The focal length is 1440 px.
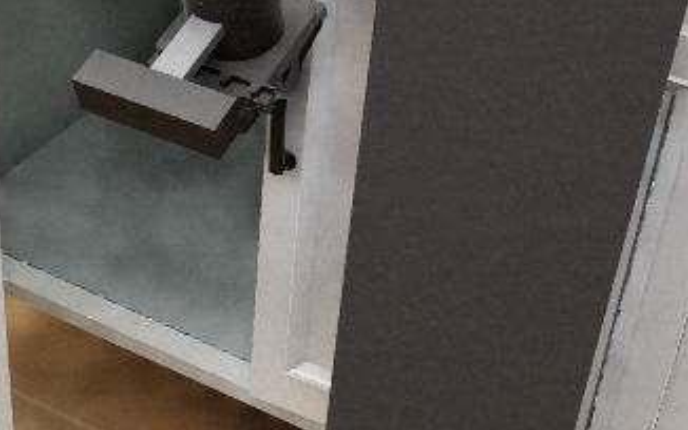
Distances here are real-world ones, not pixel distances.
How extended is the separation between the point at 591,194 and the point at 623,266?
0.26 m

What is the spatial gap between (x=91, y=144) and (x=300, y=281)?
435 mm

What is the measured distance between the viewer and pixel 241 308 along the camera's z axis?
4.110 ft

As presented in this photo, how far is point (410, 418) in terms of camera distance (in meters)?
0.82

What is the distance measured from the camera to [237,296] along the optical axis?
126.5 cm

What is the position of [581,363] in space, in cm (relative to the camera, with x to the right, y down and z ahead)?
(12.6, 7.9, 75.9)

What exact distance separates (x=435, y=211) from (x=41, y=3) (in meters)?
0.70

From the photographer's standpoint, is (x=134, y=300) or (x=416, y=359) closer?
(x=416, y=359)

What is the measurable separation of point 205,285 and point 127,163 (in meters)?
0.19

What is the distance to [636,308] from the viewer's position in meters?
0.94

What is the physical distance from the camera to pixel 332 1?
36.33 inches

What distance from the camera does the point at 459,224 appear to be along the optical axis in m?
0.73

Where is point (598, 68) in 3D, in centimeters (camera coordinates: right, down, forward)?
(11.7, -6.7, 65.5)

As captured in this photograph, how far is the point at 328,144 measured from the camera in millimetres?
993

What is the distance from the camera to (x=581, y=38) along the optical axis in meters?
0.65

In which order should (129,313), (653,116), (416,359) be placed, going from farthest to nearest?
1. (129,313)
2. (416,359)
3. (653,116)

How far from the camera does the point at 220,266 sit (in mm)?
1295

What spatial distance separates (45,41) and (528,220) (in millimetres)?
756

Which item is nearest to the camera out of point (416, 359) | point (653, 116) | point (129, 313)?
point (653, 116)

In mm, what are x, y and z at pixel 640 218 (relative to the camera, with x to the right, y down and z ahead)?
(190, 2, 913)

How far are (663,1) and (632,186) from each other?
3.97 inches

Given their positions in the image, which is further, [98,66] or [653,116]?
[98,66]
